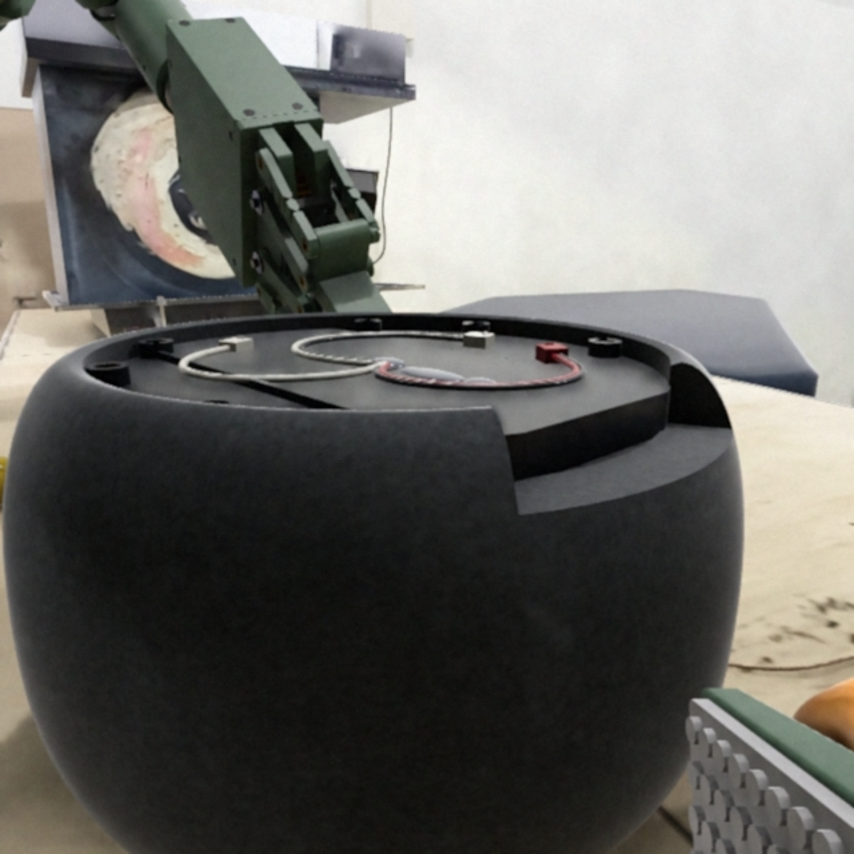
If you want to line up with point (667, 495), is it a left or a right move? Answer: right
Please report the up or down distance, in the wrist camera image, between the gripper's pointing line and point (39, 386). In m, please. Answer: up 0.056
How far should you strafe to line up with point (34, 458)? In m, please. Answer: left 0.054
Quick check: fingertips to point (39, 386), along the approach axis, how far? In m, please. Number only. Answer: 0.025
Which direction along the image's vertical axis must the gripper shift to point at point (34, 458)? Answer: up
